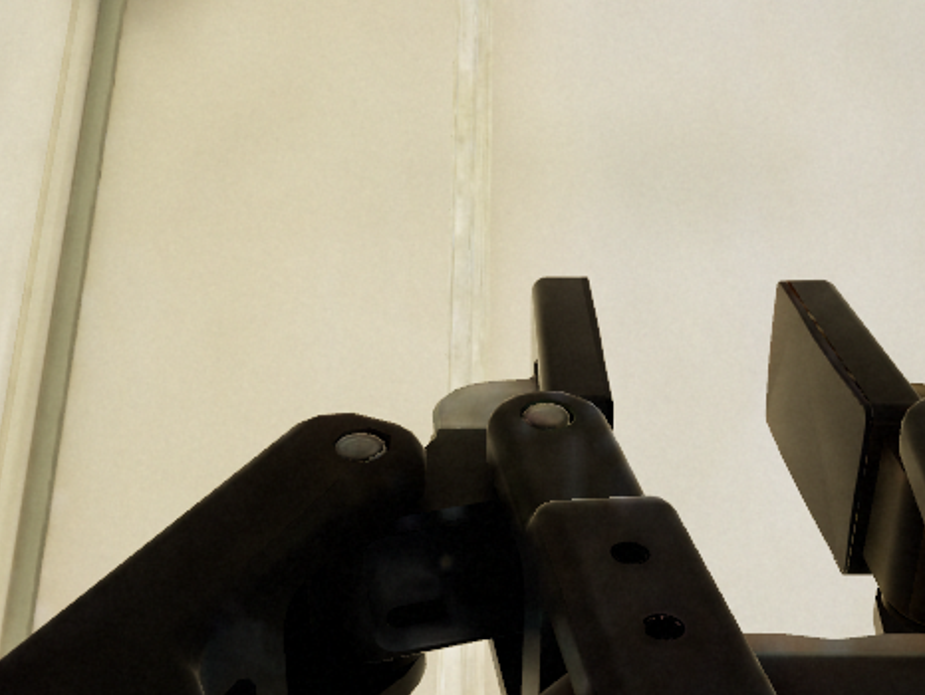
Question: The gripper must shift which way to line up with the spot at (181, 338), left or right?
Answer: Left.

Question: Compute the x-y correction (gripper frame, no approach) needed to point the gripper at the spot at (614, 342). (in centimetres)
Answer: Right: 1.5 centimeters / down: 8.0 centimeters.

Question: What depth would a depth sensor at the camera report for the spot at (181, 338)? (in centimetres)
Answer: 33.7 centimeters.

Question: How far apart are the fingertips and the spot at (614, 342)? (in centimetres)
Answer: 19.0 centimeters.

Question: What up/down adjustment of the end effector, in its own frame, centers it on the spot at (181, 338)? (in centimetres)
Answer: Down: 6.9 centimeters.

